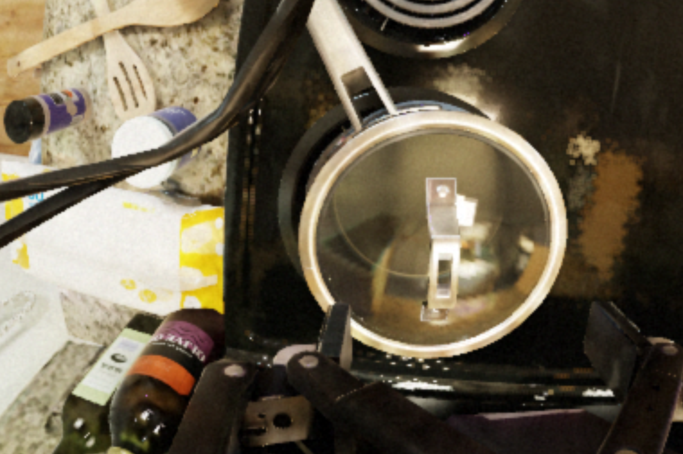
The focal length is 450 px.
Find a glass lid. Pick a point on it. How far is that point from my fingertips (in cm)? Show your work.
Where the fingertips would meet: at (468, 314), depth ≈ 16.8 cm
Glass lid: at (471, 270), depth ≈ 28.5 cm
Forward = object depth - fingertip depth = 28.5 - 16.8 = 11.7 cm
Right of the fingertips ≈ 2.2 cm
Down from the fingertips ≈ -0.4 cm
Total distance = sqrt(forward^2 + right^2 + down^2) = sqrt(11.7^2 + 2.2^2 + (-0.4)^2) = 11.9 cm
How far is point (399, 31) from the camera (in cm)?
36.6
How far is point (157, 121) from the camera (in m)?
0.361
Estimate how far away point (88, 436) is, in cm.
33.1
